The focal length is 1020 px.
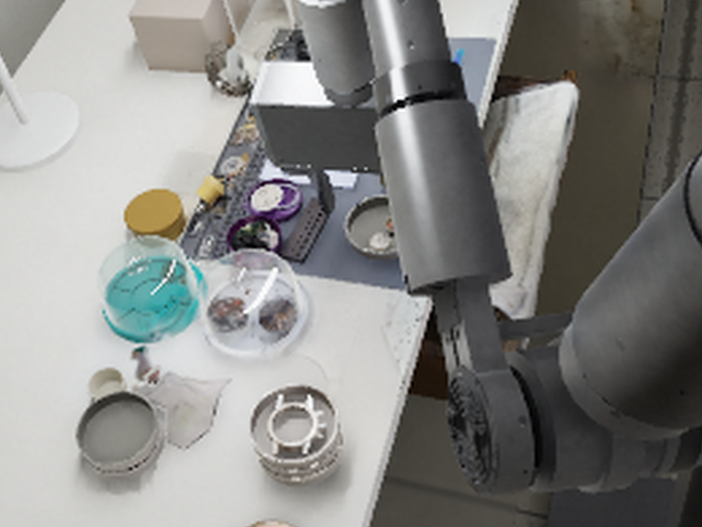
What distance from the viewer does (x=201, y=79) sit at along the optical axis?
3.649ft

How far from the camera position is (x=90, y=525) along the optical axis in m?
0.782

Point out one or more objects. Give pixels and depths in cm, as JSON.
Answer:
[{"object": "clear dome", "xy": [249, 304], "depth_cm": 84.0}, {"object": "crumpled translucent sheet", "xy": [187, 428], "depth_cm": 82.1}]

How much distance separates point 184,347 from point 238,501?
15.8cm

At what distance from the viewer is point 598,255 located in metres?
1.816

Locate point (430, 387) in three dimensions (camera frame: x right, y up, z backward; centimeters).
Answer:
(6.9, -11.2, -95.5)

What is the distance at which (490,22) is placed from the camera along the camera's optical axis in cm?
110.9

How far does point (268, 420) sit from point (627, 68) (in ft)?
3.038

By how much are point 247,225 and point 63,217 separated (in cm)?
20.0

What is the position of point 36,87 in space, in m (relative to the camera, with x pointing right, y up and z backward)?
(-0.366, 0.205, -1.143)

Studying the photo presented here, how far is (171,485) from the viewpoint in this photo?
2.618ft

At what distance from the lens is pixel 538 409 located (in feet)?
1.864

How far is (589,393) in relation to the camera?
51.5cm

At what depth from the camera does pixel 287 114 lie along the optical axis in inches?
30.50
